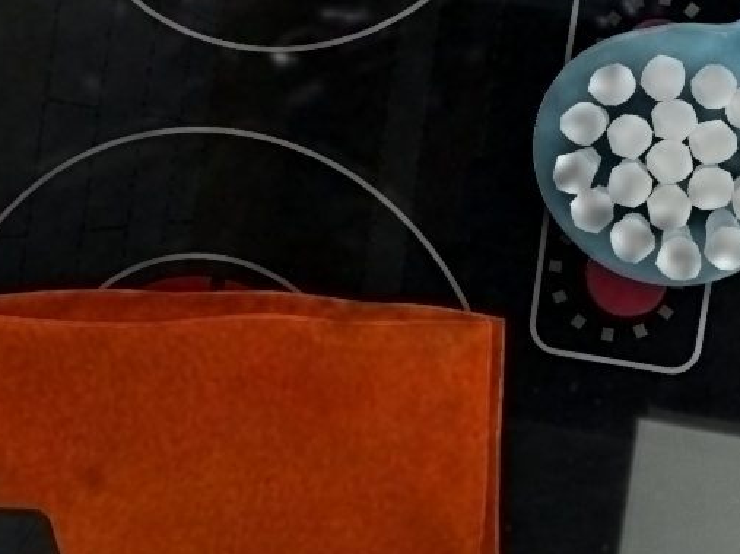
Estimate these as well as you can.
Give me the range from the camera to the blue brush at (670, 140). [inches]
around 5.1in
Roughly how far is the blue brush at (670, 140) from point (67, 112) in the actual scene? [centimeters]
around 11.0cm
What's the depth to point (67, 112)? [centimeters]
around 17.7cm
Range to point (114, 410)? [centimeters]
around 17.1cm
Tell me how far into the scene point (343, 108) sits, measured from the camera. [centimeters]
around 16.5cm
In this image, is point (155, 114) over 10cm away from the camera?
yes
